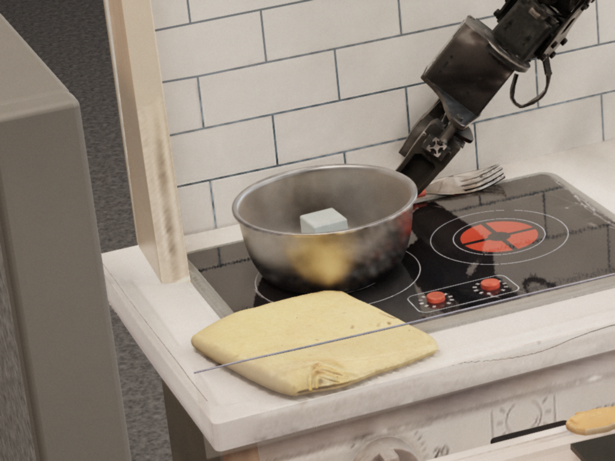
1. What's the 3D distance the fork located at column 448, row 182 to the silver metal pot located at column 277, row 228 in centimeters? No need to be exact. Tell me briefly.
About 15 cm, straight-line.
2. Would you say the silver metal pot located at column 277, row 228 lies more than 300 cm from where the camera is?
No.
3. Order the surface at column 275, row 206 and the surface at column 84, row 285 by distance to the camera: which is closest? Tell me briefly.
The surface at column 84, row 285, it seems.
